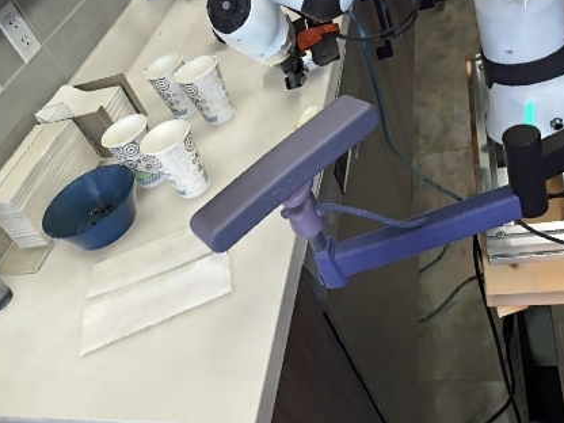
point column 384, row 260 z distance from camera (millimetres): 488
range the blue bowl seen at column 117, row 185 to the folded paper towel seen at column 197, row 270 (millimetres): 292
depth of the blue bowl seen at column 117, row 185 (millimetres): 1025
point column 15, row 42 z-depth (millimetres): 1147
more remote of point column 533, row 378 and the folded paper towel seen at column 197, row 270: point column 533, row 378
